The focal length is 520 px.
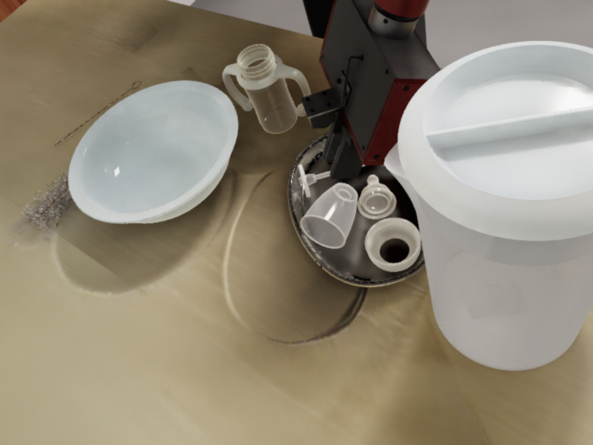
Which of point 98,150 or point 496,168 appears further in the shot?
point 98,150

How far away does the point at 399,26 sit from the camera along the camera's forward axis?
1.314 ft

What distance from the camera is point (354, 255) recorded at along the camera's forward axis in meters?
0.502

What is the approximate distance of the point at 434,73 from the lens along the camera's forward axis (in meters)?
0.389

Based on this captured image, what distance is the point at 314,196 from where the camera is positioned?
0.553 m

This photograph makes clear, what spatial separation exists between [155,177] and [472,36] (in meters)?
1.421

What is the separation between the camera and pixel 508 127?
0.273 m

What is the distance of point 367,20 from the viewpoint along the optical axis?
42.0cm

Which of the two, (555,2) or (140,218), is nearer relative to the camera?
(140,218)

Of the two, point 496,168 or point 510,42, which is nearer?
point 496,168

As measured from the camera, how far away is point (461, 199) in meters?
0.254

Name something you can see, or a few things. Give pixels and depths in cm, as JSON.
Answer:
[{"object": "clear silicone teat", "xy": [377, 208], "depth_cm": 52.4}, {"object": "pale blue bowl", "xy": [181, 134], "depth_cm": 64.6}, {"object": "baby bottle", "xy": [269, 89], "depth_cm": 56.3}, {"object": "clear bottle cap", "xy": [333, 219], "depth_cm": 47.9}, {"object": "white collar ring", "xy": [377, 234], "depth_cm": 50.0}, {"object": "bottle brush", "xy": [67, 188], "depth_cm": 64.2}]

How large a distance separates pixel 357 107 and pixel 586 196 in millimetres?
234

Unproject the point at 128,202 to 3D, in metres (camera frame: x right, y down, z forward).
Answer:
(-0.195, -0.023, 0.604)

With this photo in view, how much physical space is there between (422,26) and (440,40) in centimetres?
80.4

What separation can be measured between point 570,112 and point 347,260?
27.0 cm

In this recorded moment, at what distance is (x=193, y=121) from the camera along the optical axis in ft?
2.100

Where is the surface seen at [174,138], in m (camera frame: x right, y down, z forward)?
(-0.153, -0.104, 0.648)
